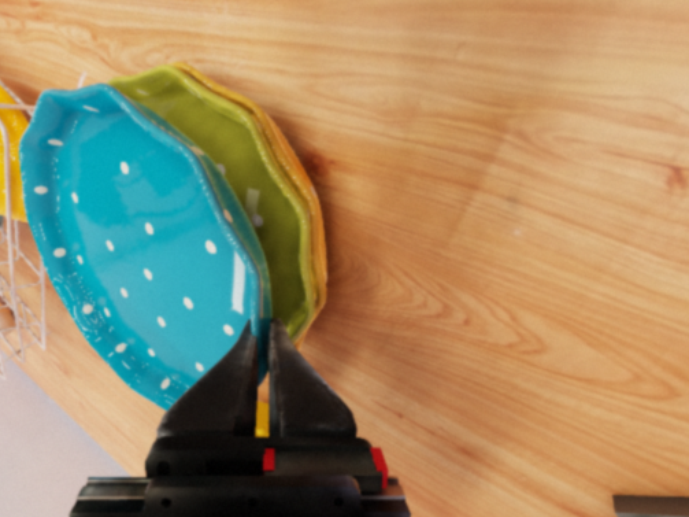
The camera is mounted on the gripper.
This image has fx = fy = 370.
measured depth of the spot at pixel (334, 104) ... 18 cm
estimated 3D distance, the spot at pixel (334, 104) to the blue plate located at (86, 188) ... 15 cm
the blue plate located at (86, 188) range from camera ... 19 cm
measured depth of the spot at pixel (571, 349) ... 18 cm
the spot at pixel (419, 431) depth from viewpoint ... 23 cm
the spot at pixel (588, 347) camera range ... 18 cm
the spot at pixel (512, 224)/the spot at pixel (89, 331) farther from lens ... The spot at pixel (89, 331)
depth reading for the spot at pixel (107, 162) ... 17 cm
